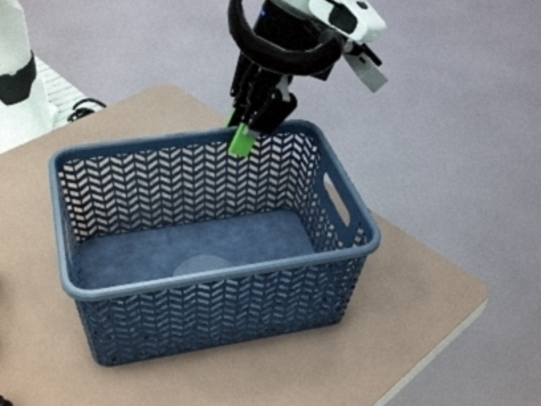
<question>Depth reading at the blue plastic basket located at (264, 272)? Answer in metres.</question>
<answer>Around 0.70 m.</answer>
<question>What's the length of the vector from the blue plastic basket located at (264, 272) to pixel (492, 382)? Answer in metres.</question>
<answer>Looks like 1.37 m.</answer>
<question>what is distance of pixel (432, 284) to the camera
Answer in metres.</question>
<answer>0.87 m.</answer>
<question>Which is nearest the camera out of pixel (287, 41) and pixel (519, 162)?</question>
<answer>It looks like pixel (287, 41) is nearer.</answer>
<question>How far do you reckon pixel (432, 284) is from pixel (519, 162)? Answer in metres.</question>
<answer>Around 1.85 m.</answer>
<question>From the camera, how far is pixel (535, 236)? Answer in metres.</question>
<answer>Depth: 2.31 m.</answer>
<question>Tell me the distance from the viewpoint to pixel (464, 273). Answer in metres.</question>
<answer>Depth: 0.89 m.</answer>
